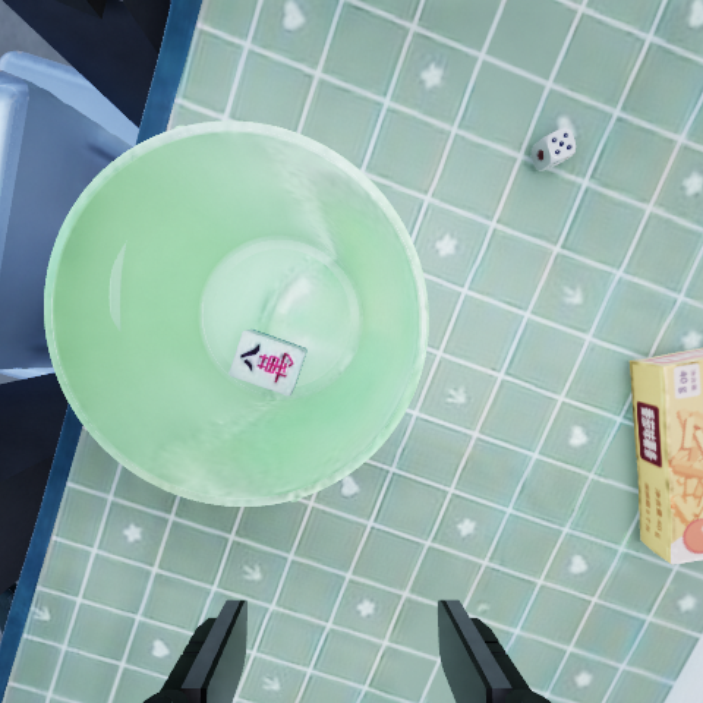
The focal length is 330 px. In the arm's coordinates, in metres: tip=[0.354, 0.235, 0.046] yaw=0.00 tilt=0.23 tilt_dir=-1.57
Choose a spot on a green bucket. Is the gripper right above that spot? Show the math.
Green bucket: at (339, 281)
Going straight down, the gripper lands at: (337, 458)
Offset right in the image ≈ 0.001 m
Offset up in the image ≈ 0.133 m
Image right, in the arm's axes = (cos(yaw), sin(yaw)) = (cos(0.00), sin(0.00)) = (1.000, 0.000)
Image up, in the arm's axes = (-sin(yaw), cos(yaw)) = (0.000, 1.000)
Move = offset right * image right + offset up * image up = 0.001 * (1.000, 0.000) + 0.133 * (0.000, 1.000) = (0.001, 0.133) m
Goal = tip + move = (0.354, 0.235) + (0.001, 0.133) = (0.355, 0.368) m
Distance to move = sqrt(0.001^2 + 0.133^2) = 0.133 m
Lined up (within 0.02 m)? 0.133 >= 0.02, so no
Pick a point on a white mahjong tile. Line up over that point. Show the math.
White mahjong tile: at (265, 356)
Going straight down, the gripper lands at: (337, 458)
Offset right in the image ≈ -0.048 m
Offset up in the image ≈ 0.083 m
Image right, in the arm's axes = (cos(yaw), sin(yaw)) = (cos(0.00), sin(0.00)) = (1.000, 0.000)
Image up, in the arm's axes = (-sin(yaw), cos(yaw)) = (0.000, 1.000)
Move = offset right * image right + offset up * image up = -0.048 * (1.000, 0.000) + 0.083 * (0.000, 1.000) = (-0.048, 0.083) m
Goal = tip + move = (0.354, 0.235) + (-0.048, 0.083) = (0.306, 0.318) m
Distance to move = sqrt((-0.048)^2 + 0.083^2) = 0.096 m
Lined up before moving (within 0.02 m)? 0.096 >= 0.02, so no
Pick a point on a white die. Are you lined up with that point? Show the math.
White die: at (548, 148)
Going straight down, the gripper lands at: (337, 458)
Offset right in the image ≈ 0.134 m
Offset up in the image ≈ 0.214 m
Image right, in the arm's axes = (cos(yaw), sin(yaw)) = (cos(0.00), sin(0.00)) = (1.000, 0.000)
Image up, in the arm's axes = (-sin(yaw), cos(yaw)) = (0.000, 1.000)
Move = offset right * image right + offset up * image up = 0.134 * (1.000, 0.000) + 0.214 * (0.000, 1.000) = (0.134, 0.214) m
Goal = tip + move = (0.354, 0.235) + (0.134, 0.214) = (0.488, 0.449) m
Distance to move = sqrt(0.134^2 + 0.214^2) = 0.252 m
Lined up (within 0.02 m)? 0.252 >= 0.02, so no
